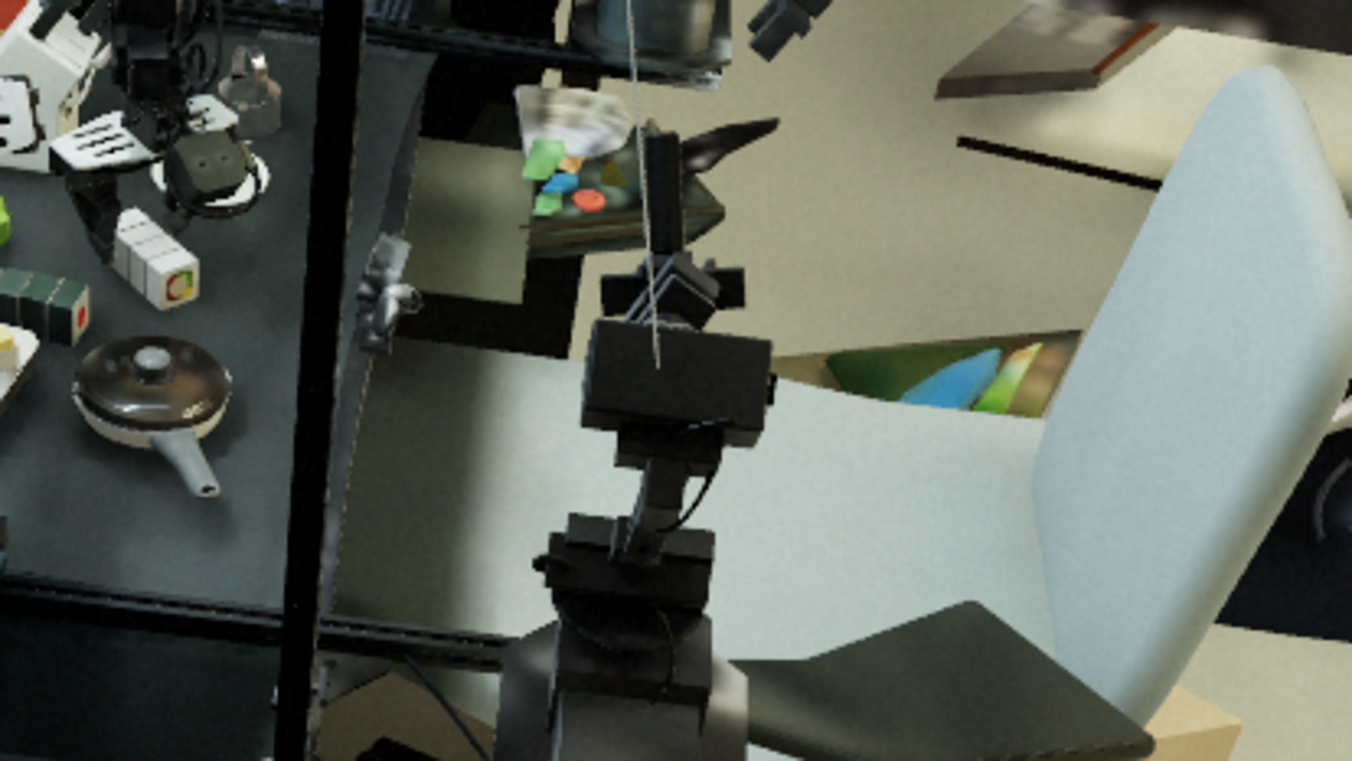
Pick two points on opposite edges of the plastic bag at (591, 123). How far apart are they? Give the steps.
Actual size ≈ 11.6 cm
Endpoints: (520, 120), (633, 126)
Apparent size = √((633 - 520)² + (126 - 120)²) = 113 px
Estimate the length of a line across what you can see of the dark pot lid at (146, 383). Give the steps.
Actual size ≈ 11.2 cm
Endpoints: (75, 383), (227, 383)
Apparent size = 227 - 75 = 152 px
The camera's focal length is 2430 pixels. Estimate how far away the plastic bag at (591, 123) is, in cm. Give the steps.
Distance from the camera = focal length × actual size / apparent size = 2430 × 11.6 / 113 = 249.5 cm
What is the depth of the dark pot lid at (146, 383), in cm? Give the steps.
Distance from the camera = focal length × actual size / apparent size = 2430 × 11.2 / 152 = 179.1 cm
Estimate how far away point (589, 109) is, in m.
2.472
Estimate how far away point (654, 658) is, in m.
1.569
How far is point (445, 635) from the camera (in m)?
1.663
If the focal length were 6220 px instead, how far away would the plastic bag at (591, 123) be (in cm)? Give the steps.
Distance from the camera = focal length × actual size / apparent size = 6220 × 11.6 / 113 = 638.5 cm
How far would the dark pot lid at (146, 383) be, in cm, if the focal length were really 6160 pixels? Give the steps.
Distance from the camera = focal length × actual size / apparent size = 6160 × 11.2 / 152 = 453.9 cm
